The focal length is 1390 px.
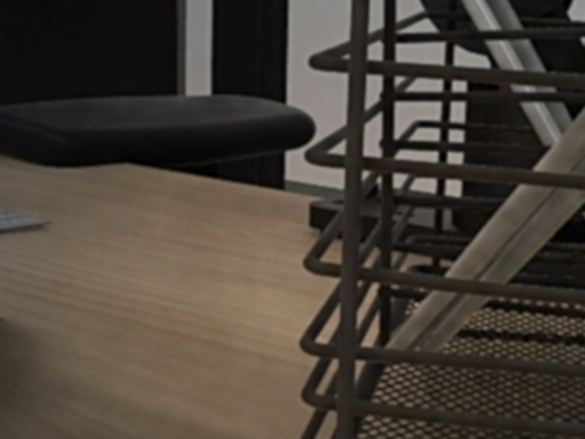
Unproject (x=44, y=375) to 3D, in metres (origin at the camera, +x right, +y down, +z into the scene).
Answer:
(-0.073, 0.046, 0.413)

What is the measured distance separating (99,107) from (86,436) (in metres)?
0.513

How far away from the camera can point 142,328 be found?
464 millimetres

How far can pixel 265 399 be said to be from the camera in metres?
0.395

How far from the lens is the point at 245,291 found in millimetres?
517

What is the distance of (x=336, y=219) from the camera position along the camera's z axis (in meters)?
0.260

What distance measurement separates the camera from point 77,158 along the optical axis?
2.556 feet

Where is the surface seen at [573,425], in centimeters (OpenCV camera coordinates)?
(4.6, 3.4, 22.3)

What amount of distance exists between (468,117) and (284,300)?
0.398 ft

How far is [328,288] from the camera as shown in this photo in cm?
52.4

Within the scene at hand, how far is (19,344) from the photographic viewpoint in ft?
1.457

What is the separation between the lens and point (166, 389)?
40.2 centimetres

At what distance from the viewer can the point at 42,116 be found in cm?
81.0

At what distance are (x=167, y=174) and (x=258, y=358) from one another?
349 millimetres

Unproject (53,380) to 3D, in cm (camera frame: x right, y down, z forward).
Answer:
(-6.9, 4.7, 40.9)

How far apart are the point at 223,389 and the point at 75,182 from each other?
356 millimetres
